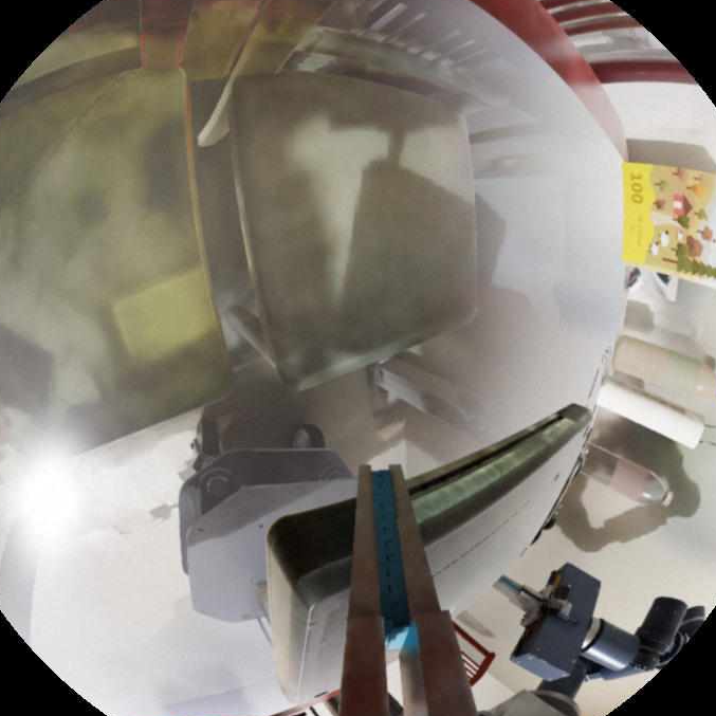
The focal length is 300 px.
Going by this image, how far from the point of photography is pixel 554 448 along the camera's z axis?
166mm

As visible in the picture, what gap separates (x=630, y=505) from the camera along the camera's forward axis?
19.90 inches

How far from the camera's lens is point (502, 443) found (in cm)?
16.1

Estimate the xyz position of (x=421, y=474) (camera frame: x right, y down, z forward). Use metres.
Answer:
(0.028, 0.051, 0.124)

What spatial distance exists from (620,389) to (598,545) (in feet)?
2.294

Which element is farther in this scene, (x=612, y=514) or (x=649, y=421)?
(x=612, y=514)

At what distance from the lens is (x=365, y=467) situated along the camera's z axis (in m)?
0.084

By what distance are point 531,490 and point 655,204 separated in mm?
460

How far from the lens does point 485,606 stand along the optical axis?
1.229m

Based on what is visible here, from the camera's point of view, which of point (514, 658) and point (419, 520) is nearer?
point (419, 520)

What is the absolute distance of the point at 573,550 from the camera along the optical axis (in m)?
0.692

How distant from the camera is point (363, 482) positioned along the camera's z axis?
3.04 inches

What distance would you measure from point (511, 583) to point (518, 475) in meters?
0.296

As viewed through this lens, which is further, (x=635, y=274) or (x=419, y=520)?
(x=635, y=274)

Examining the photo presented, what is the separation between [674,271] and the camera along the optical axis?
0.247 metres

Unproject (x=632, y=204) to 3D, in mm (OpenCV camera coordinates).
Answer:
(417, -231, 277)

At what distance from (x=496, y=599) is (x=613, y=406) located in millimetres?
1482
